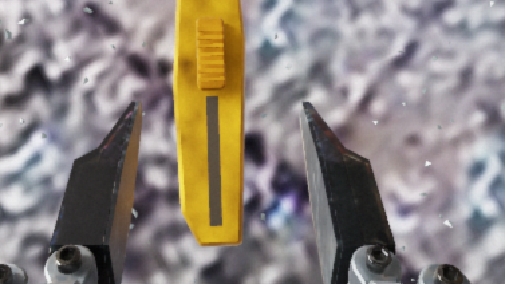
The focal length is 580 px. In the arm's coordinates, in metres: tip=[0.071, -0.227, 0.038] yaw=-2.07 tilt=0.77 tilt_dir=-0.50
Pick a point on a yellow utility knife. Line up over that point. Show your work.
Yellow utility knife: pixel (196, 95)
Going straight down, the gripper lands at: (220, 113)
Offset right in the image ~ -0.009 m
Offset up in the image ~ 0.006 m
Image right, in the arm's axes = (cos(yaw), sin(yaw)) = (cos(-2.07), sin(-2.07)) = (-0.479, -0.878)
Image up, in the arm's axes = (-sin(yaw), cos(yaw)) = (0.878, -0.479)
Move = offset right * image right + offset up * image up = -0.009 * (-0.479, -0.878) + 0.006 * (0.878, -0.479) = (0.010, 0.005) m
Target = tip + move = (0.071, -0.227) + (0.010, 0.005) = (0.081, -0.222) m
Distance to move = sqrt(0.010**2 + 0.005**2) = 0.011 m
Lined up to begin with (within 0.02 m)? 0.011 < 0.02, so yes
